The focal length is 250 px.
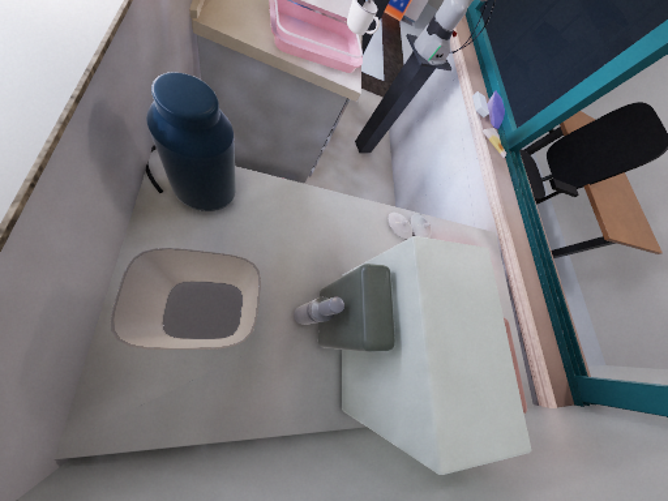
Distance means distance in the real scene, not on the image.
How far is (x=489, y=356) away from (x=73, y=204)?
2.331 feet

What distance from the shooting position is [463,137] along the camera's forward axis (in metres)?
1.36

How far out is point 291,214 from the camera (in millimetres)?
735

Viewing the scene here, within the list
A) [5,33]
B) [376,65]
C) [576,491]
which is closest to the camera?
[5,33]

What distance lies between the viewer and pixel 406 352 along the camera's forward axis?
0.42 metres

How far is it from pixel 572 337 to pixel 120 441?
1.43m

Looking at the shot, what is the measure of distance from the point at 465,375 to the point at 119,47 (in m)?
0.81

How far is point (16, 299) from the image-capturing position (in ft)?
0.99

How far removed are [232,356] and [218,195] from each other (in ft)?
1.23

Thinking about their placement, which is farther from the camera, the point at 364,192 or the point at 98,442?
the point at 364,192

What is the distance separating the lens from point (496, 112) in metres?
1.26

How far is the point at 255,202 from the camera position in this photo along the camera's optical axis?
703mm

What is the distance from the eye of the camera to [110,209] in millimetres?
483

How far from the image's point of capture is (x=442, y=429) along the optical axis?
0.35 meters

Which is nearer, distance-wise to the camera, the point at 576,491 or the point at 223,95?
the point at 576,491

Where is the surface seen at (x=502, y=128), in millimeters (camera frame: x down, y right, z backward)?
(-637, 882, -1292)

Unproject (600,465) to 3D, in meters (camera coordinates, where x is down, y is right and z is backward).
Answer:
(0.399, 0.496, -0.460)
